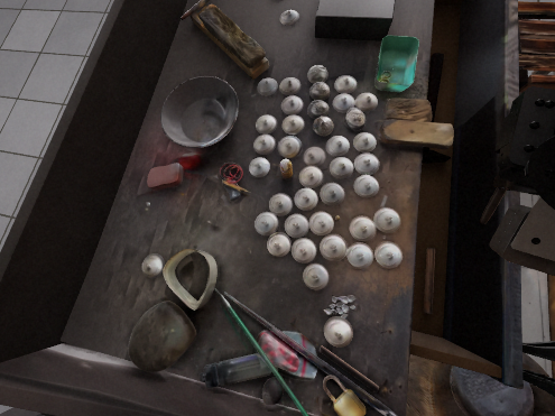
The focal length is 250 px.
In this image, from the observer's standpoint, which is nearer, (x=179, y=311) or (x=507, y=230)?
(x=507, y=230)

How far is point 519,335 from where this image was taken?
27.7 cm

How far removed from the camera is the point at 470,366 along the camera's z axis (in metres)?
0.277

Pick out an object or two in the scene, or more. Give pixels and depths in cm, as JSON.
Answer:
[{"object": "off-white lid", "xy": [358, 231], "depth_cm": 28.9}, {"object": "green plastic container", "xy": [405, 59], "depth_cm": 34.2}, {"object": "dark stone", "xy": [148, 343], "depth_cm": 25.7}, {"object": "thin green rod", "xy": [277, 375], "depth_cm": 24.6}, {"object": "large round grey container", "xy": [199, 110], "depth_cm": 35.4}]

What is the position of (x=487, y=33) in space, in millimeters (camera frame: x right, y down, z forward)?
(337, -284, 412)

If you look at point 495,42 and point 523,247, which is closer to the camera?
point 523,247

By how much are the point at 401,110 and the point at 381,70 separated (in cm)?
6.8

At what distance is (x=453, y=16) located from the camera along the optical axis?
1.708 ft

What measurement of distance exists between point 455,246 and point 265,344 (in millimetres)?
327

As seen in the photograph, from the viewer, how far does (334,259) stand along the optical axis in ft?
0.942

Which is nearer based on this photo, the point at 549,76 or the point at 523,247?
the point at 523,247

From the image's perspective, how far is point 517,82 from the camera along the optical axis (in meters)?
0.347

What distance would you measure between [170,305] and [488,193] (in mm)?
429

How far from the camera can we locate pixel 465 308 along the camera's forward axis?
0.346 metres

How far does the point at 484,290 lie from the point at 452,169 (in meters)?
0.216

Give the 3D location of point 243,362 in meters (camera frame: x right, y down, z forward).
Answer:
(-0.038, 0.164, 0.260)

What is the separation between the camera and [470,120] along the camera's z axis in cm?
41.5

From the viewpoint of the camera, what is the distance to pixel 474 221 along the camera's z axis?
0.359 metres
